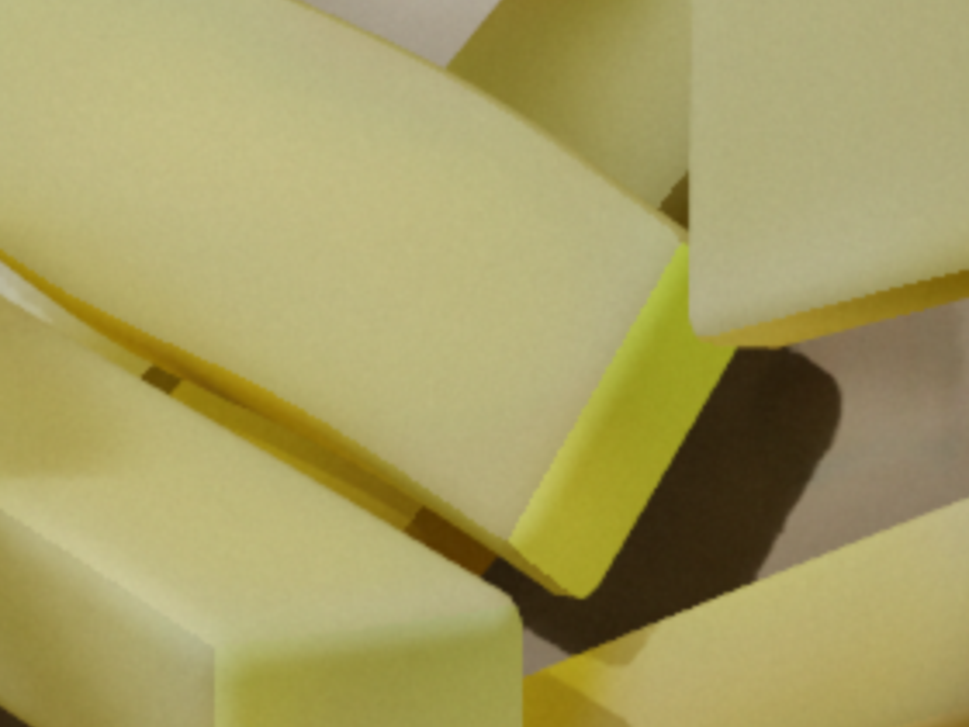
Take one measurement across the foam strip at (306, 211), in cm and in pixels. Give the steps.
Actual span ≈ 2.7 cm
Endpoints: (205, 390), (401, 46)
Span in pixels = sqrt((401 - 205)^2 + (390 - 46)^2) = 396 px
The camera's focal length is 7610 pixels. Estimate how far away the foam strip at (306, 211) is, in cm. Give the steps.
Distance from the camera = focal length * actual span / span in pixels = 7610 * 2.7 / 396 = 51.9 cm
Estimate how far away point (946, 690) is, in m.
0.476
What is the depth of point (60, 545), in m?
0.493
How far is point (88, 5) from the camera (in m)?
0.548
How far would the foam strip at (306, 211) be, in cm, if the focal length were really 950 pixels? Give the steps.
Distance from the camera = focal length * actual span / span in pixels = 950 * 2.7 / 396 = 6.5 cm
